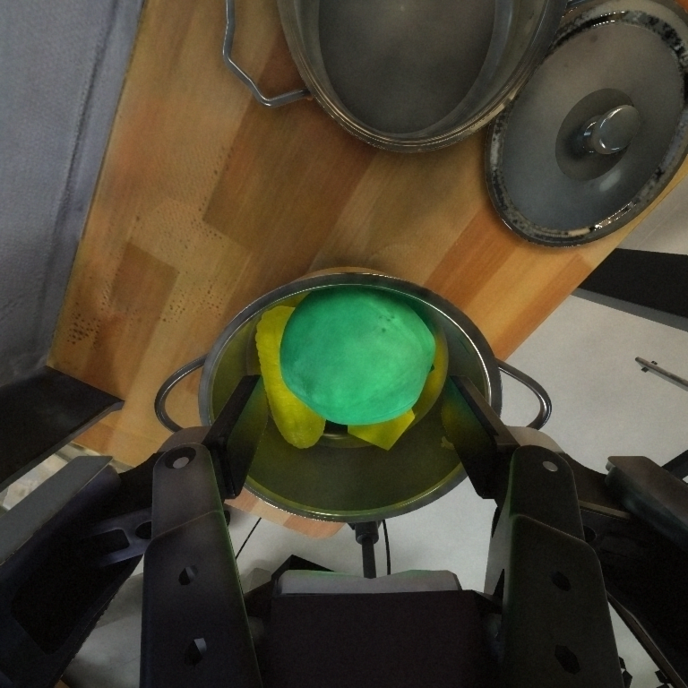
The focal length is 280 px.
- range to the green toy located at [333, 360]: 0.10 m.
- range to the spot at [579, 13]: 0.12 m.
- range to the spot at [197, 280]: 0.16 m.
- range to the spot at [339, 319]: 0.10 m.
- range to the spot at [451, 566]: 1.23 m.
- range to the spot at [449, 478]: 0.14 m.
